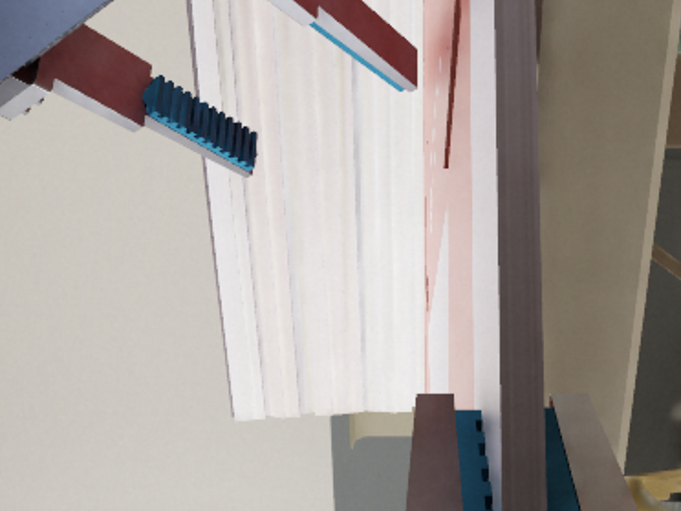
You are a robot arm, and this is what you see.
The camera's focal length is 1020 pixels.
The camera sees the spot at pixel (486, 325) at a depth of 8.8 cm.
Of the spot at pixel (237, 24) and the spot at pixel (376, 319), the more distant from the viewpoint is the spot at pixel (376, 319).
Seen from the camera, the spot at pixel (242, 250) lies at a depth of 74.0 cm.
